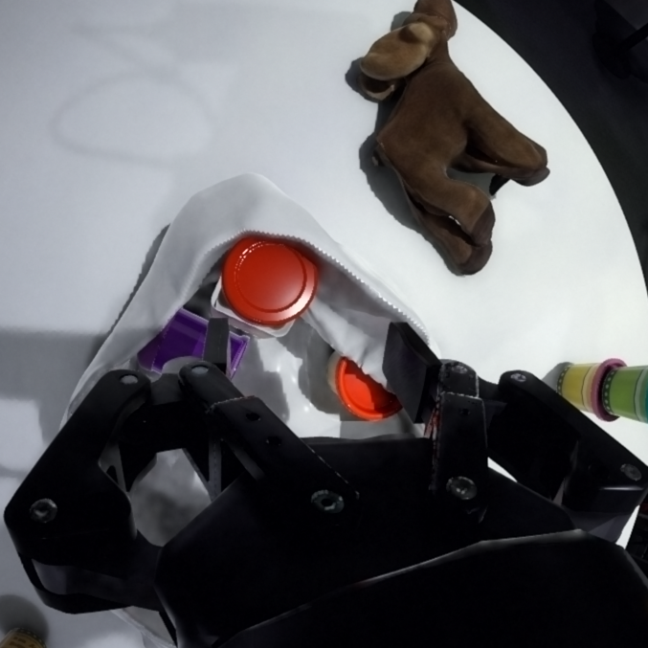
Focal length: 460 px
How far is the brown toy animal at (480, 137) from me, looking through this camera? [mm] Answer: Approx. 286 mm.
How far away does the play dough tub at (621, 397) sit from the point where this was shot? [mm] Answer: Approx. 287 mm.
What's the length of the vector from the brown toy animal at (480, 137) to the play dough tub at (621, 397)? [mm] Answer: Approx. 214 mm.
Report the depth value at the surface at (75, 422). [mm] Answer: Approx. 87 mm.
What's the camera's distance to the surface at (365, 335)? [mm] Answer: Approx. 238 mm.
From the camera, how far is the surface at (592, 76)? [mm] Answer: Approx. 1324 mm.
